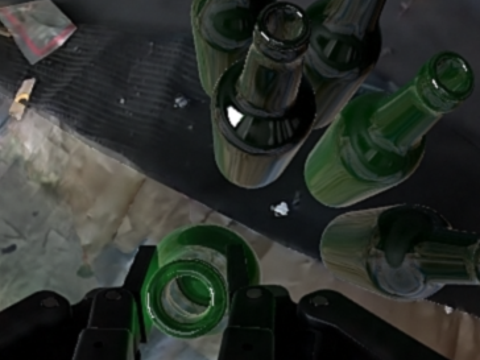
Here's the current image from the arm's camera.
<question>What forward advance puts the fingertips level with the dark glass bottle at (381, 239)? Round it. Use a full sentence.</question>
<answer>The approach-axis offset between the TCP and the dark glass bottle at (381, 239) is 9 centimetres.</answer>
<question>How much do the fingers need to go left or right to get in line with the dark glass bottle at (381, 239)? Round it. Use a full sentence.</question>
<answer>The TCP must translate sideways to align with the dark glass bottle at (381, 239), by 12 centimetres right.</answer>
